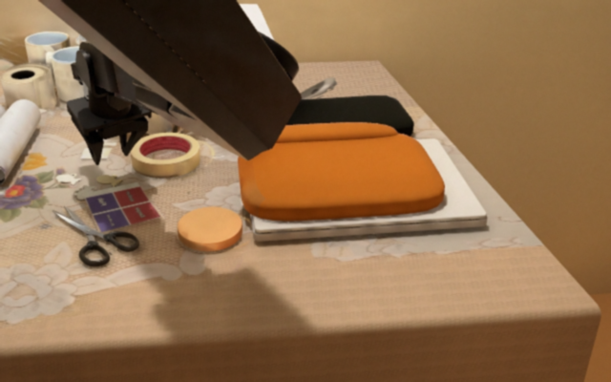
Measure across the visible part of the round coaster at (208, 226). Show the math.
Actual size ≈ 8.7 cm
Edges: (177, 228), (242, 228)
Apparent size = 242 - 177 = 65 px
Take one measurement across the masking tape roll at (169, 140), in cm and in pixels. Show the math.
Actual size ≈ 10.6 cm
Edges: (131, 155), (199, 155)
Apparent size = 199 - 131 = 68 px
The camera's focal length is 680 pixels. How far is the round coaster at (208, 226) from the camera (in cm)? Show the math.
Depth = focal length × actual size / apparent size = 680 × 8.7 / 65 = 91.0 cm
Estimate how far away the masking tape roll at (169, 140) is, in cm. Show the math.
Depth = focal length × actual size / apparent size = 680 × 10.6 / 68 = 106.0 cm
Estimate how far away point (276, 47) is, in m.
0.635
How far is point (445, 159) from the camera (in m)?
1.078
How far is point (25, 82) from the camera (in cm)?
120.0
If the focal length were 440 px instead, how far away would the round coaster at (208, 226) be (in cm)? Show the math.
Depth = focal length × actual size / apparent size = 440 × 8.7 / 65 = 58.9 cm
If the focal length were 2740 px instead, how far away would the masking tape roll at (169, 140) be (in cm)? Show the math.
Depth = focal length × actual size / apparent size = 2740 × 10.6 / 68 = 427.1 cm
